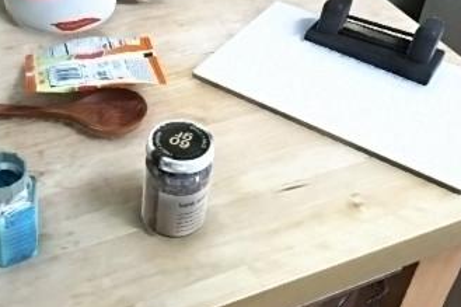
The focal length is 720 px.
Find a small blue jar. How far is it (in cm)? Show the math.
Location: (4, 219)
Edges: (1, 151), (1, 267)
Span in the image = 267 - 151 = 116 px
Real span: about 9.1 cm
Distance from the camera = focal length * real span / span in the image = 720 * 9.1 / 116 = 56.5 cm
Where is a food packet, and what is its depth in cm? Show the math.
Location: (91, 72)
Edges: (25, 68), (156, 58)
Span in the image = sqrt((156 - 25)^2 + (68 - 58)^2) = 131 px
Real span: about 13.7 cm
Distance from the camera = focal length * real span / span in the image = 720 * 13.7 / 131 = 75.3 cm
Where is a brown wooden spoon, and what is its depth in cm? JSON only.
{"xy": [112, 114], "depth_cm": 71.7}
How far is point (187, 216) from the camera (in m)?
0.584
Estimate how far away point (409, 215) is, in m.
0.639
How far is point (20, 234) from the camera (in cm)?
55.5
